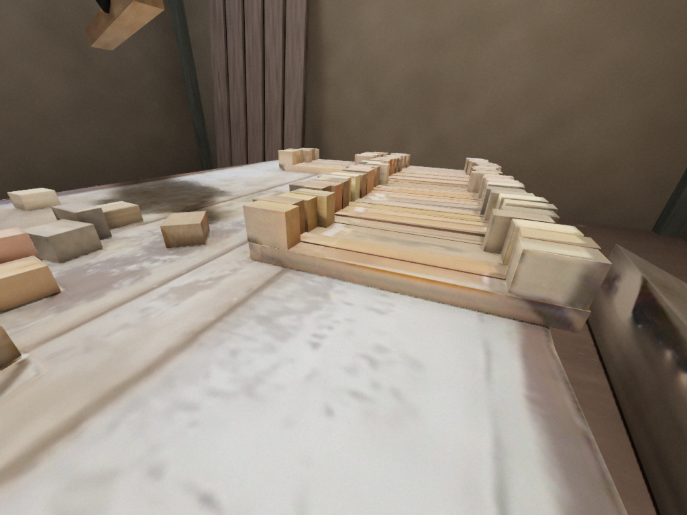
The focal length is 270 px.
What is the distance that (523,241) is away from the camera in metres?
0.120

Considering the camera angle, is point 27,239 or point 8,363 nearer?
point 8,363

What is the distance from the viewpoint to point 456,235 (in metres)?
0.191

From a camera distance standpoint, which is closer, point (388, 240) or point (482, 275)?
point (482, 275)

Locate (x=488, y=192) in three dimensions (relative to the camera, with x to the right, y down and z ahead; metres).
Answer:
(0.125, -0.056, 0.229)

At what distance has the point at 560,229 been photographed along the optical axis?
136 mm

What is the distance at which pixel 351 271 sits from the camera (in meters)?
0.147

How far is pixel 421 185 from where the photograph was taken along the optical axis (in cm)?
35.9

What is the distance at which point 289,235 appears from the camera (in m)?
0.156

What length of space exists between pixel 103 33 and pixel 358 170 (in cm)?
23.5

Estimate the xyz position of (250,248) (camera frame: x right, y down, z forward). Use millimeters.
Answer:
(-59, -6, 168)

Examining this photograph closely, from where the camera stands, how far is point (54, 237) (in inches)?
6.18

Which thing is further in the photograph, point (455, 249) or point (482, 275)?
point (455, 249)

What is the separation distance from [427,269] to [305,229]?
3.47 inches

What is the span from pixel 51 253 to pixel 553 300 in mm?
271

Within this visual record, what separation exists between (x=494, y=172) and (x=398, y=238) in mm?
222

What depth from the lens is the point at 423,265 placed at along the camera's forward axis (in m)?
0.145
